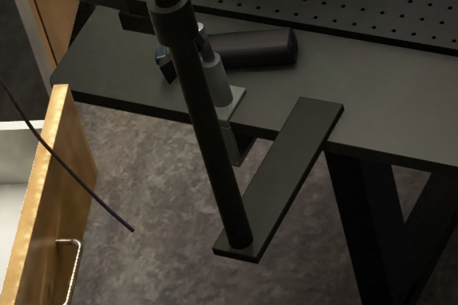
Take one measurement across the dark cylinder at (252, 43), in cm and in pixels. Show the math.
Real span: about 4.4 cm
Edge pixels: (251, 30), (254, 67)
Apparent span = sqrt((254 - 251)^2 + (67 - 30)^2) = 37 px
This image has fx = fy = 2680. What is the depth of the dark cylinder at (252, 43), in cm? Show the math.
Distance = focal length * real span / apparent span = 2680 * 4.4 / 37 = 318.7 cm
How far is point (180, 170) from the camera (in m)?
4.152
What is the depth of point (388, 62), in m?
3.125
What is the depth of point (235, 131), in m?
3.131
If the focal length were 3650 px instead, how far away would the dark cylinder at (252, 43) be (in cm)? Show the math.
Distance = focal length * real span / apparent span = 3650 * 4.4 / 37 = 434.1 cm
